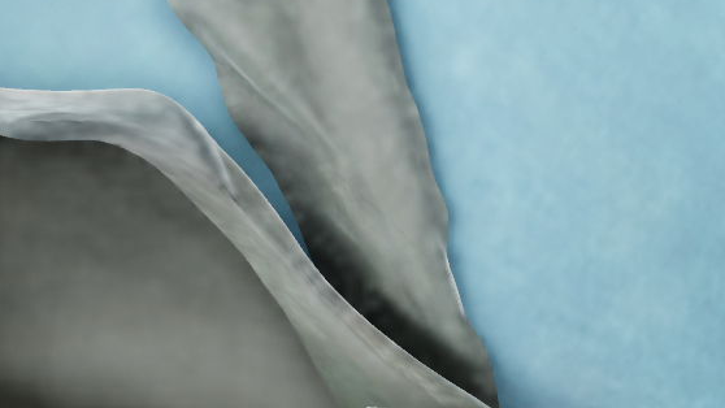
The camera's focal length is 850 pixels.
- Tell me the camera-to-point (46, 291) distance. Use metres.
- Point (46, 291) sits about 0.203 m away.
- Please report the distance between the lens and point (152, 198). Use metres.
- I'd say 0.199 m.
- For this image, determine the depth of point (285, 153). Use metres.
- I'd say 0.201 m.
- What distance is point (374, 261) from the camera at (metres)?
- 0.200 m, roughly.
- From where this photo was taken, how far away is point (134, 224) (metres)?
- Approximately 0.201 m.
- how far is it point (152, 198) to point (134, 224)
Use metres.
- Roughly 0.008 m.
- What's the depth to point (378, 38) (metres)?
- It's about 0.193 m away.
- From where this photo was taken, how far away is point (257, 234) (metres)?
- I'd say 0.172 m.
